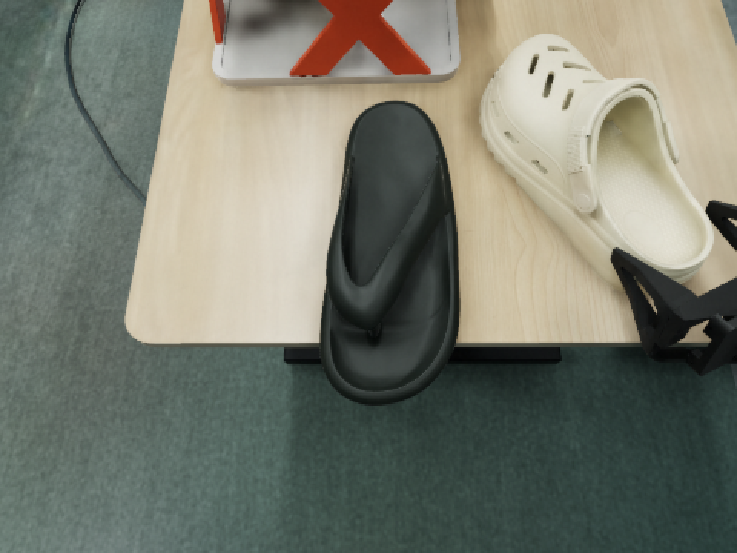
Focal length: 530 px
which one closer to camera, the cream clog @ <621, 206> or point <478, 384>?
The cream clog @ <621, 206>
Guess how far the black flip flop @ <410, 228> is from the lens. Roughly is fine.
43 cm
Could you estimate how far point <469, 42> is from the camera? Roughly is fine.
57 cm
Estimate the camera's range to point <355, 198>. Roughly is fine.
47 cm
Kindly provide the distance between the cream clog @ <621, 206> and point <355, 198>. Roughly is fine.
23 cm
